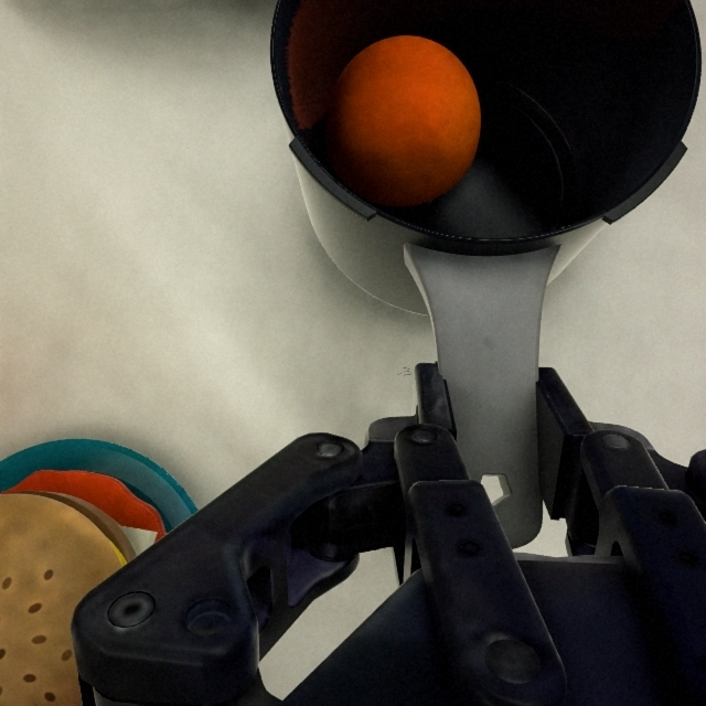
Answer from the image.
> What's the camera's distance to pixel (259, 310)? Roughly is fine.
25 centimeters
> Give me the range from the camera to pixel (220, 375). Roughly is fine.
24 centimeters
> Is pixel (47, 554) nearer than 11 centimeters to the camera or not? Answer yes or no.
No
